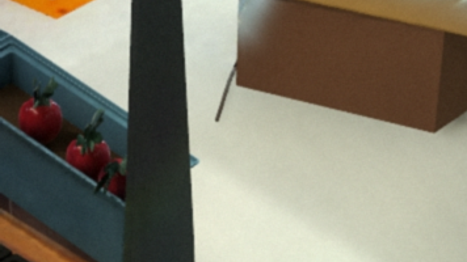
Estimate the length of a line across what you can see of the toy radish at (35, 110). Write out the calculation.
Actual size ≈ 4.1 cm
Edges: (20, 110), (61, 110)
Size in pixels = 61 − 20 = 41 px
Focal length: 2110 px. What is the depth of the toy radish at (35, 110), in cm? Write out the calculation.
Distance = focal length × actual size / size in pixels = 2110 × 4.1 / 41 = 211.0 cm
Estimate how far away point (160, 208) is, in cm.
201.2
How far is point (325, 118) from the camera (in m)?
3.399
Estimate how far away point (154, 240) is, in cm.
202.6
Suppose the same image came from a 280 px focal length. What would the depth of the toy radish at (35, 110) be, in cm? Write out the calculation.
Distance = focal length × actual size / size in pixels = 280 × 4.1 / 41 = 28.0 cm
